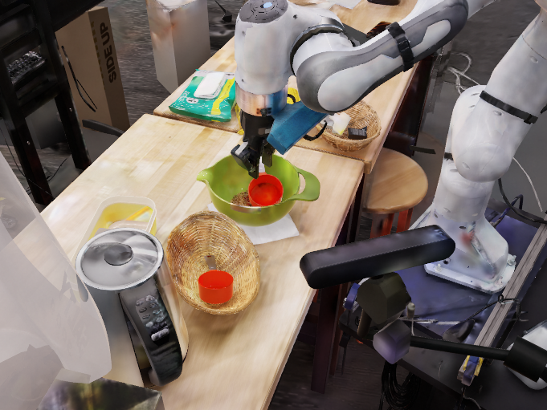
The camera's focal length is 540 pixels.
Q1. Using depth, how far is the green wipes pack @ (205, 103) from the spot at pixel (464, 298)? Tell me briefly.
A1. About 788 mm apart.

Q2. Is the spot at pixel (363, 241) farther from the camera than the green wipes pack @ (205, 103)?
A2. nope

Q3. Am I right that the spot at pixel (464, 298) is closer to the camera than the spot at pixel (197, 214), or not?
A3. nope

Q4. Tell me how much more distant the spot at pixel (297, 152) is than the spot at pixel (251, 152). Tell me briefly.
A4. Something like 317 mm.

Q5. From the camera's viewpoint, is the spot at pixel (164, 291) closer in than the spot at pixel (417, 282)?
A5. yep

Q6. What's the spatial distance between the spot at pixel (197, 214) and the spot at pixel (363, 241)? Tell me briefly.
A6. About 497 mm, straight-line.

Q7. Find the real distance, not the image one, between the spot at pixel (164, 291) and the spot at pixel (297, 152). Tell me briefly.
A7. Somewhere around 649 mm.

